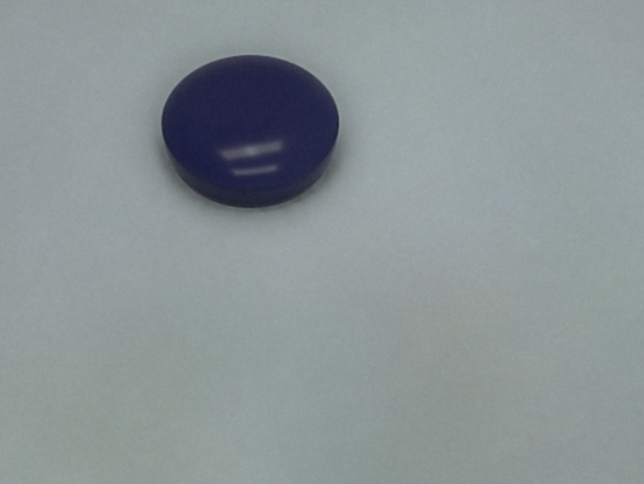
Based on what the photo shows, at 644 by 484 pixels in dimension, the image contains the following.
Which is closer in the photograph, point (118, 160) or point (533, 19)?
point (118, 160)

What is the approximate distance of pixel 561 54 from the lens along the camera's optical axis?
341 mm

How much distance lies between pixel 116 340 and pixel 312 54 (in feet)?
0.23

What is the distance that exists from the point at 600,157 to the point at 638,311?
0.03 meters

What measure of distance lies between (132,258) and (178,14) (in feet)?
0.19

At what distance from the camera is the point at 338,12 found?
13.64 inches

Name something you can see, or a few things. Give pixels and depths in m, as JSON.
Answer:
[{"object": "blue round magnet", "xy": [253, 126], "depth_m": 0.314}]

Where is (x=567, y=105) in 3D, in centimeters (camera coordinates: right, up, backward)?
(4.3, 2.4, -33.3)

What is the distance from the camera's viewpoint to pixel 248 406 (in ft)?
0.96

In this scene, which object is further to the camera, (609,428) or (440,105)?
(440,105)

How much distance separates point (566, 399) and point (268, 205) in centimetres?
6.0

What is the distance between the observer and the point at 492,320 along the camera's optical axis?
0.998 feet

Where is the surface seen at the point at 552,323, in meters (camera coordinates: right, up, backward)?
(0.037, -0.013, -0.304)

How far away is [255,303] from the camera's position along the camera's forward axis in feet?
1.00

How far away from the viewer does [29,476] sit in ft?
0.93

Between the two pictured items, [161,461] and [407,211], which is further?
[407,211]

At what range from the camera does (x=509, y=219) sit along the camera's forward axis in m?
0.32

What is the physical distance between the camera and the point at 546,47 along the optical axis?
13.47 inches
